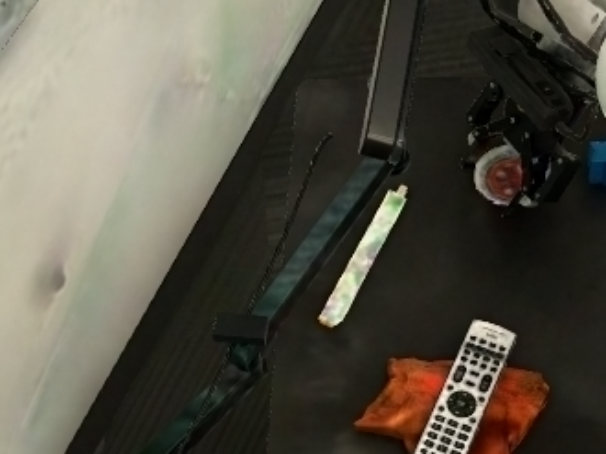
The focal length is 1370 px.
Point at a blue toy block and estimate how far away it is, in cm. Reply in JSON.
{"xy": [605, 164], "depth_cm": 150.8}
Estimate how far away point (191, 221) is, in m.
2.449
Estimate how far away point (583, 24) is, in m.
1.250
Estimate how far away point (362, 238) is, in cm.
152.4
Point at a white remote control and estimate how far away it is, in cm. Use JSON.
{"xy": [454, 443], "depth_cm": 132.4}
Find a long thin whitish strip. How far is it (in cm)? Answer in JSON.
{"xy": [377, 232], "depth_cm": 151.9}
